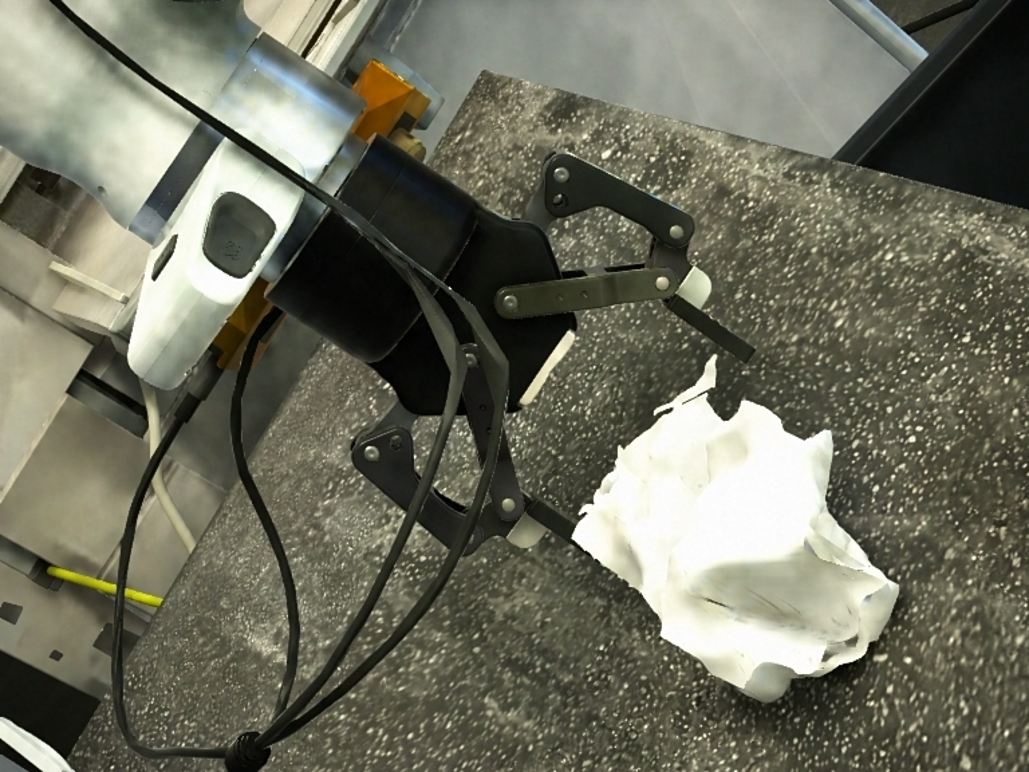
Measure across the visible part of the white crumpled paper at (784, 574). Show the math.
True span ≈ 11.8 cm
Edge pixels: (648, 429), (861, 657)
Span in the image = √((861 − 648)² + (657 − 429)²) = 312 px
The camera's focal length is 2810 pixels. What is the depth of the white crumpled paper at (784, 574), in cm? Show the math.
Depth = focal length × true span / span in the image = 2810 × 11.8 / 312 = 106.3 cm
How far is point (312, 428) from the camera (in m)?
1.34
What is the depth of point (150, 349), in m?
0.98
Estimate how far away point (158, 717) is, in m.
1.31
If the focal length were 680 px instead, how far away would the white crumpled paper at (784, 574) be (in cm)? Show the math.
Depth = focal length × true span / span in the image = 680 × 11.8 / 312 = 25.7 cm
